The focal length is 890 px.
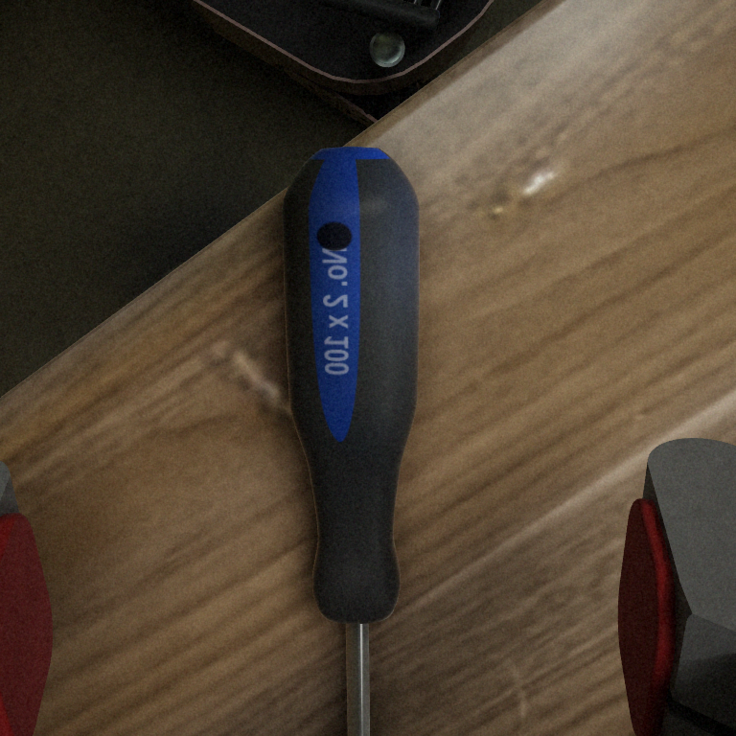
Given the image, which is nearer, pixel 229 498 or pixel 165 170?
pixel 229 498

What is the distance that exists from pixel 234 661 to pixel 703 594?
159mm

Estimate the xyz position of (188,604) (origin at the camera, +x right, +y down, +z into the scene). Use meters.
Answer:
(-0.049, 0.064, 0.240)

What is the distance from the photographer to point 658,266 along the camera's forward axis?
0.22 metres

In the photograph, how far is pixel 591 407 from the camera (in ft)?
0.76

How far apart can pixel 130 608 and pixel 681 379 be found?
0.16 m

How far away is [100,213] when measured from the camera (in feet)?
3.54

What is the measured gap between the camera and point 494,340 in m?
0.23

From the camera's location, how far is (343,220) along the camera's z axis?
0.616 feet

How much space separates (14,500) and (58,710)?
0.13 m

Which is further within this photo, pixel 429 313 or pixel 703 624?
pixel 429 313

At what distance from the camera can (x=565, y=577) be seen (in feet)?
0.78

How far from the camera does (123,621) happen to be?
24.1 cm

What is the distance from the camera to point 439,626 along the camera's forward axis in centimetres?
24.1

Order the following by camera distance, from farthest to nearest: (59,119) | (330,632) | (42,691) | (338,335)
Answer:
(59,119)
(330,632)
(338,335)
(42,691)

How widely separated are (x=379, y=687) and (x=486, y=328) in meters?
0.10

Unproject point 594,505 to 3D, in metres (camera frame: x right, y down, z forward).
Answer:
(0.060, 0.036, 0.235)
